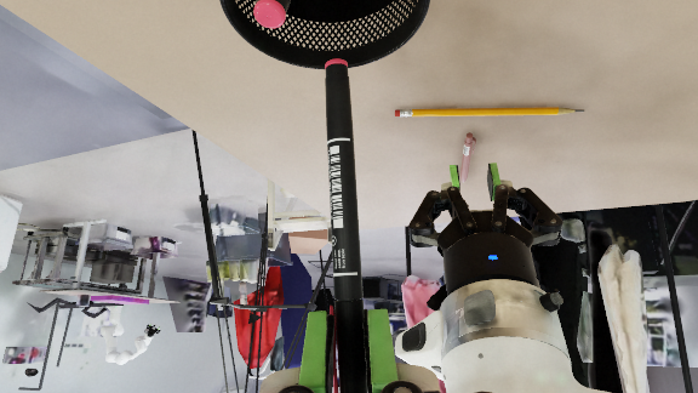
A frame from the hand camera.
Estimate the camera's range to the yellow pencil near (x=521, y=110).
17.1 inches
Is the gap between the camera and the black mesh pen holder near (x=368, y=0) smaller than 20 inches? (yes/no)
yes
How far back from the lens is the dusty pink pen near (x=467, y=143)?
19.4 inches
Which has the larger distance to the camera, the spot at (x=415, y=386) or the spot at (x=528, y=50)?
the spot at (x=528, y=50)
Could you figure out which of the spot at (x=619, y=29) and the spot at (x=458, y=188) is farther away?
the spot at (x=458, y=188)
